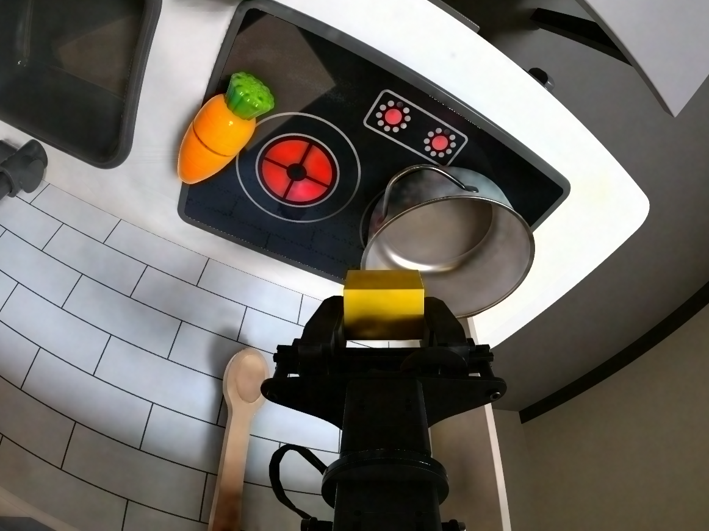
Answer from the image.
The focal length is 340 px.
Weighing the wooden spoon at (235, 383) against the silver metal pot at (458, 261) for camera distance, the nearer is the wooden spoon.
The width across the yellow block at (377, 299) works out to 39 mm.
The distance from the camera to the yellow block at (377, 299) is 164 mm.
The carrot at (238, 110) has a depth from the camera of 173 mm.
